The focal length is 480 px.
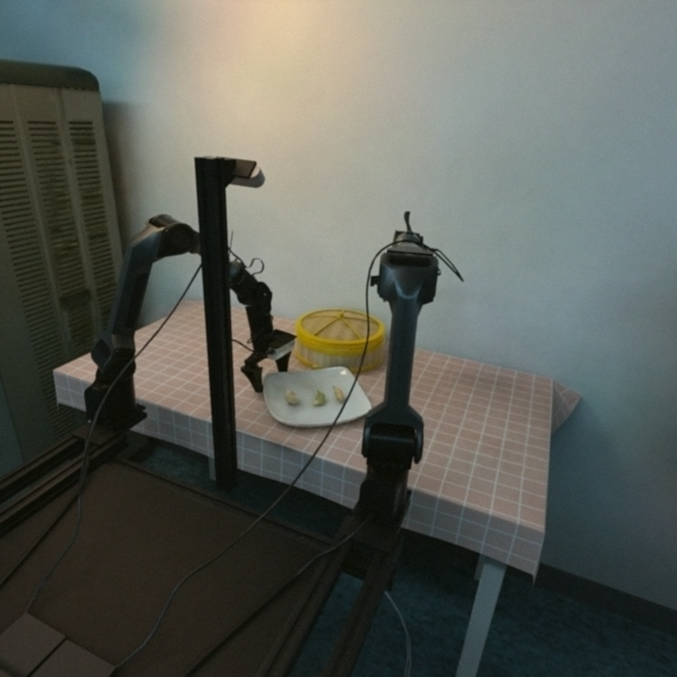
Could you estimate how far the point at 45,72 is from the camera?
131.1cm

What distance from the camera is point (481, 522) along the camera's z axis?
0.881 metres

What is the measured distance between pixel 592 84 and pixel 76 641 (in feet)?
4.561

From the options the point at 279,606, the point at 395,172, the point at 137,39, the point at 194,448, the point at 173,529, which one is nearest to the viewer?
the point at 279,606

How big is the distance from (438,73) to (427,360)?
29.32 inches

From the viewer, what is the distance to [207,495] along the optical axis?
2.961 feet

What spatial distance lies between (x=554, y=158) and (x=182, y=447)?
5.769 ft

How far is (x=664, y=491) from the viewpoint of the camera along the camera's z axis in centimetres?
133.7

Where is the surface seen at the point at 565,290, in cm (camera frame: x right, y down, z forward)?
(58.6, -12.3, 124.8)

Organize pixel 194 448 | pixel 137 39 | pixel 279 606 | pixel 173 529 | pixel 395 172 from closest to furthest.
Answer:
pixel 279 606
pixel 173 529
pixel 194 448
pixel 395 172
pixel 137 39

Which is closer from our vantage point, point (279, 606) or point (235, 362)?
point (279, 606)

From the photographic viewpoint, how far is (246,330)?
152.8cm

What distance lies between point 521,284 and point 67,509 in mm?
1145

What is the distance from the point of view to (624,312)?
121.2 centimetres

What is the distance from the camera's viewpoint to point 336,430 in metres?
1.069

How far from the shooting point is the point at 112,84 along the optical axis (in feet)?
5.147

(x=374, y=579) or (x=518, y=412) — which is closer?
(x=374, y=579)

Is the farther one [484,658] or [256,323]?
[484,658]

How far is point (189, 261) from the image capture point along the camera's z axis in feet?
5.612

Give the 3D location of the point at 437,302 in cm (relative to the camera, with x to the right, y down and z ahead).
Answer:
(28.7, -10.3, 139.9)

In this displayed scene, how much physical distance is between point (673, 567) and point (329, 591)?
4.054ft

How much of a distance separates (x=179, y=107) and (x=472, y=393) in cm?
122.6

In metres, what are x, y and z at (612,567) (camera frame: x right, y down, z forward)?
(0.840, 0.702, 1.486)
